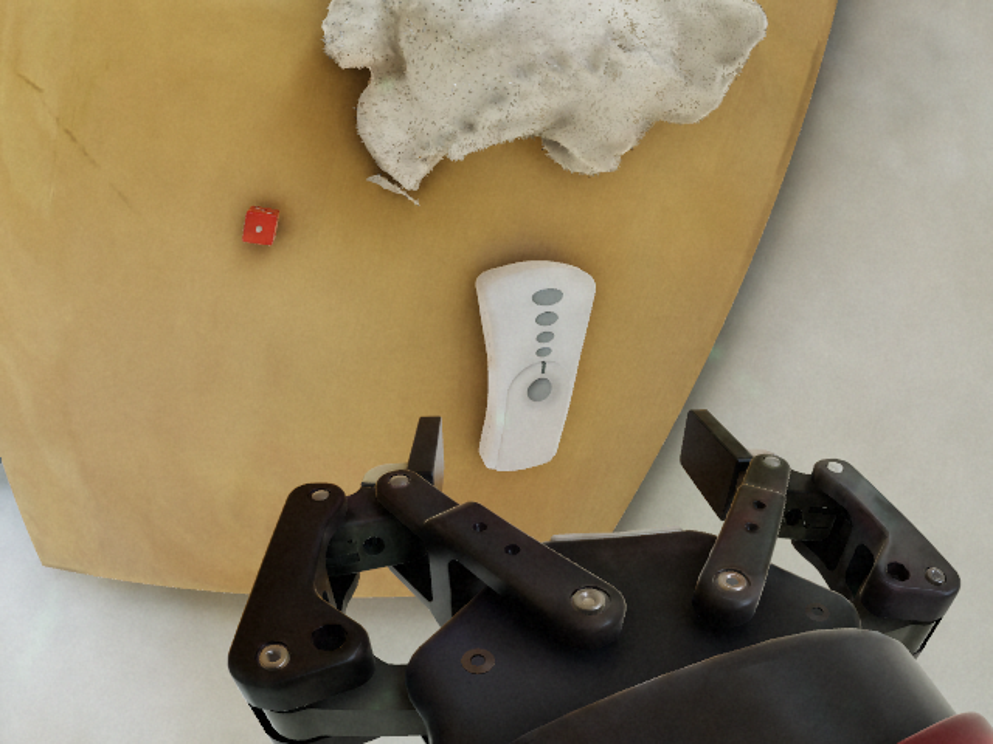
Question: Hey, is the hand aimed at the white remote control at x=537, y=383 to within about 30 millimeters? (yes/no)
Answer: yes

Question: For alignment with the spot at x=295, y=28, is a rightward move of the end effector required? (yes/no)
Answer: no

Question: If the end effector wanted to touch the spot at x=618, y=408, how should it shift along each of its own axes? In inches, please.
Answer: right 2.7 inches, down 2.3 inches and forward 6.0 inches

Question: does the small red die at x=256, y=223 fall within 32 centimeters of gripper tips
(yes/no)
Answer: yes

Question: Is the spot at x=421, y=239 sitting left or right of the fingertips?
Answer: left

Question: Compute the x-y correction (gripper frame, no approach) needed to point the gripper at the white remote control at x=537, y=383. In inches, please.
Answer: right 0.1 inches and down 0.6 inches

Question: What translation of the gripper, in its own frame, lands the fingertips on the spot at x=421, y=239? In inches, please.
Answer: left 2.2 inches, up 2.4 inches and forward 3.5 inches

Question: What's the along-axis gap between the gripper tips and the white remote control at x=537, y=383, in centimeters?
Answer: around 8.6 centimeters

